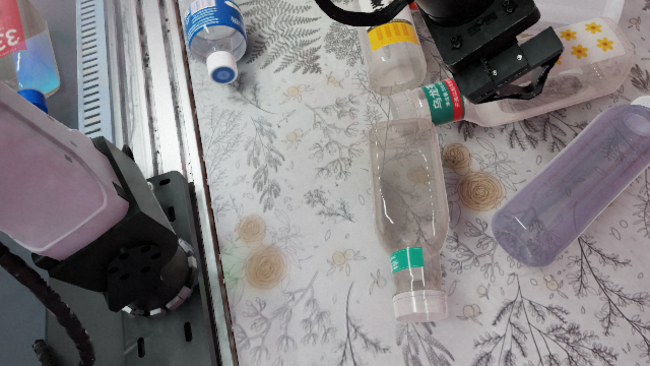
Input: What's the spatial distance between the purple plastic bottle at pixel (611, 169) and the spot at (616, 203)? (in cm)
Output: 5.6
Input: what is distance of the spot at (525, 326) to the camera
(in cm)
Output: 37.2
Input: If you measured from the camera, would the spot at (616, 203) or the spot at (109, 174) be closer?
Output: spot at (109, 174)
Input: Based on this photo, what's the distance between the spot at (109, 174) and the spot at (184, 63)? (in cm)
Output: 31.2
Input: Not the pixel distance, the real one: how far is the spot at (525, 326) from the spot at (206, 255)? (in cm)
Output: 27.8
